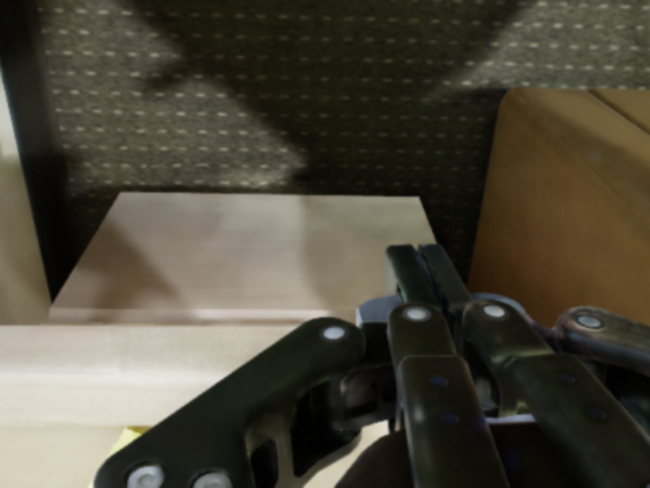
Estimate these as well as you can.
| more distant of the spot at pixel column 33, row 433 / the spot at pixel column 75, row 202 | the spot at pixel column 75, row 202 |
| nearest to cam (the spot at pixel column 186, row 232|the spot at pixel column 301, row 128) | the spot at pixel column 186, row 232 |
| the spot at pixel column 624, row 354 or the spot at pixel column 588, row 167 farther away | the spot at pixel column 588, row 167 |
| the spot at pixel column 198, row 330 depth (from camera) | 167mm |
